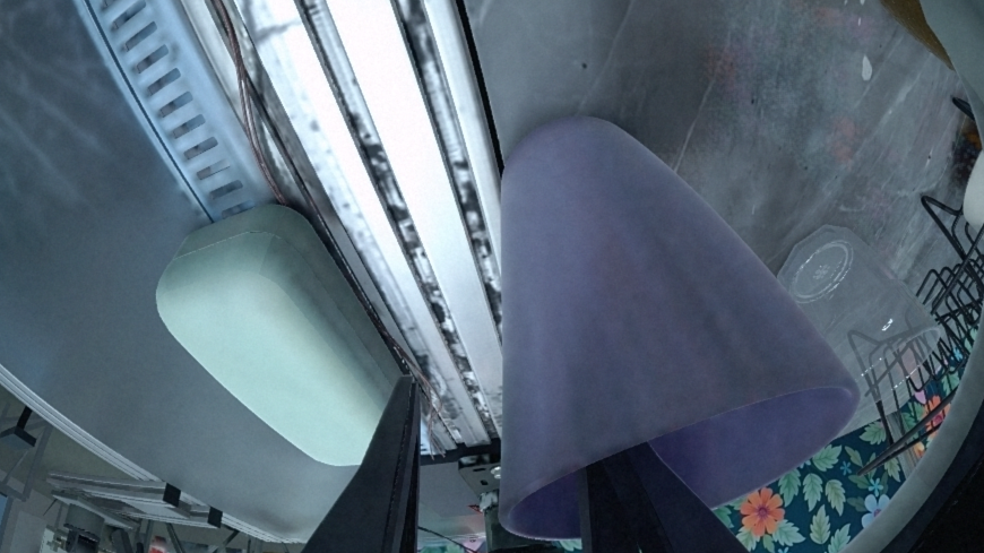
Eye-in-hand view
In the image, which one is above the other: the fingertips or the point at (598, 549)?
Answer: The fingertips
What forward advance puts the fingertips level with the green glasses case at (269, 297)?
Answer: About 1.5 in
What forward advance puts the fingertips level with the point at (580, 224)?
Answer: About 0.7 in
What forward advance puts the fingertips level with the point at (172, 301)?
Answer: About 1.5 in
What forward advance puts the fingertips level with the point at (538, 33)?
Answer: About 3.5 in
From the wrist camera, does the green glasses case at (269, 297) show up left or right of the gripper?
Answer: Left
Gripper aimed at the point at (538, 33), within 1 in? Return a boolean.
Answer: False
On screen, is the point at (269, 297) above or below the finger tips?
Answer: Above
